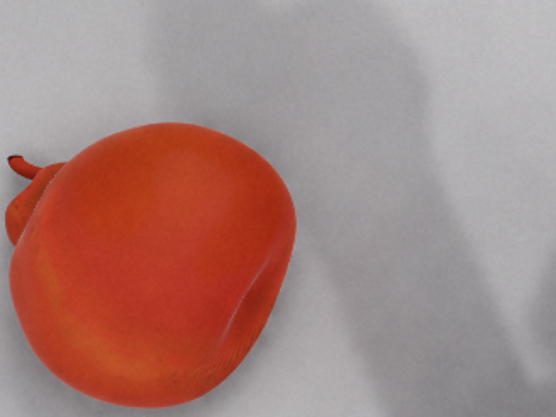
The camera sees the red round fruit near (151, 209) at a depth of 190 mm.
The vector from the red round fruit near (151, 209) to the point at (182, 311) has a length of 31 mm.
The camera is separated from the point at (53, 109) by 251 mm.
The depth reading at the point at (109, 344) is 185 mm.
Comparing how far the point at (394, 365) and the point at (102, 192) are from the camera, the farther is the point at (394, 365).
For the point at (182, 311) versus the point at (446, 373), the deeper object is the point at (446, 373).
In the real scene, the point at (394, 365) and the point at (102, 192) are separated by 125 mm, point to point.
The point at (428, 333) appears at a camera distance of 246 mm.
